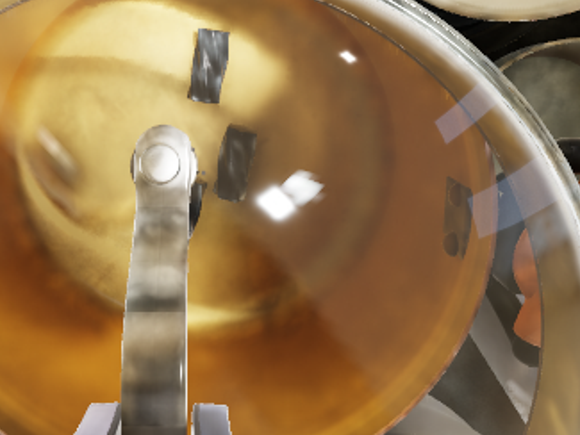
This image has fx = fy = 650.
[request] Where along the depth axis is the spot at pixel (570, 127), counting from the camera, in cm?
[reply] 38.8 centimeters
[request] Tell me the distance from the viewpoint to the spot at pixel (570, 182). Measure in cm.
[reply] 16.8 centimeters
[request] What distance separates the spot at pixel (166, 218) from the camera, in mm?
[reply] 135 millimeters
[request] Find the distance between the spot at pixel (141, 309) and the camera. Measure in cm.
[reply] 11.9 centimeters
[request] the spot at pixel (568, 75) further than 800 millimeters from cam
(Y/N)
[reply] N
